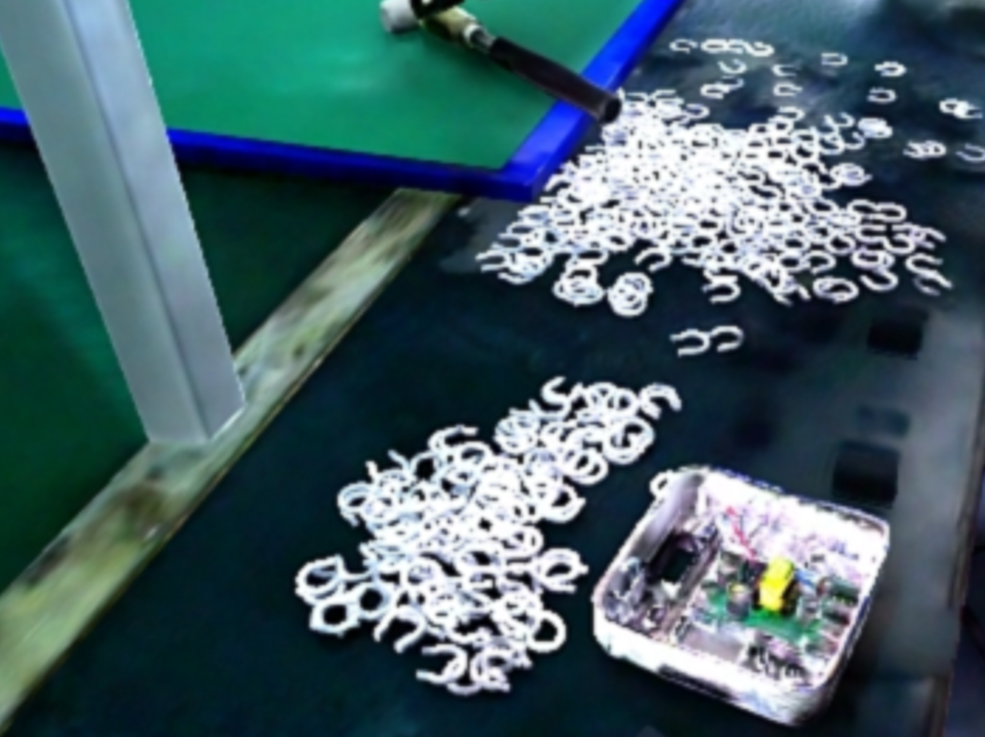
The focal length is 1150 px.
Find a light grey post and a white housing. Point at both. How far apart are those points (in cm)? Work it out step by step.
Light grey post: pixel (102, 167), depth ≈ 47.1 cm
White housing: pixel (778, 547), depth ≈ 51.1 cm
Difference in the image plane ≈ 32.6 cm
Depth difference = 51.1 − 47.1 = 4.0 cm
Straight-line distance = √(difference in the image plane² + depth difference²) = √(32.6² + 4.0²) = 32.8 cm
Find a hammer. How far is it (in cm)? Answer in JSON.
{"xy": [395, 9], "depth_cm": 89.7}
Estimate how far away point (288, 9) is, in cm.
95.7
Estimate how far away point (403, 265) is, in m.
0.695
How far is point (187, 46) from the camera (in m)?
0.904
